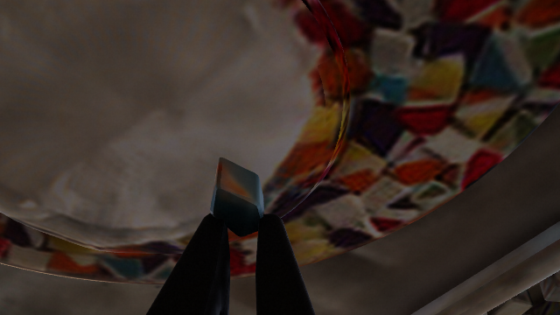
the spot at pixel (55, 32) depth from viewpoint ... 4.6 inches
camera range to the spot at pixel (334, 277) ... 8.3 inches
estimated depth of the spot at pixel (417, 283) ... 8.5 inches
the spot at pixel (368, 283) or the spot at pixel (223, 290) nearer camera ... The spot at pixel (223, 290)
closest to lens, the spot at pixel (134, 44) or the spot at pixel (357, 288) ... The spot at pixel (134, 44)
